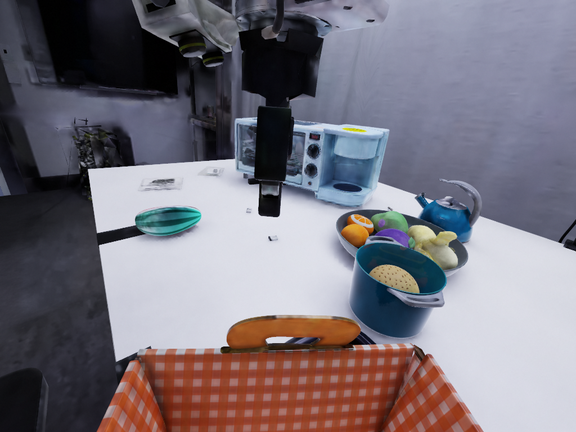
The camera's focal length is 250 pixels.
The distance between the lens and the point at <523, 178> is 100 centimetres.
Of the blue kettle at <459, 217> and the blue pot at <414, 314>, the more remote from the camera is the blue kettle.
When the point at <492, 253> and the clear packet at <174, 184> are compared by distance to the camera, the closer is the point at <492, 253>.
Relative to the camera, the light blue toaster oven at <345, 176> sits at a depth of 81 centimetres.
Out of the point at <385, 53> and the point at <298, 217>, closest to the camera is the point at <298, 217>.
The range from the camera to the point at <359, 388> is 17 centimetres.
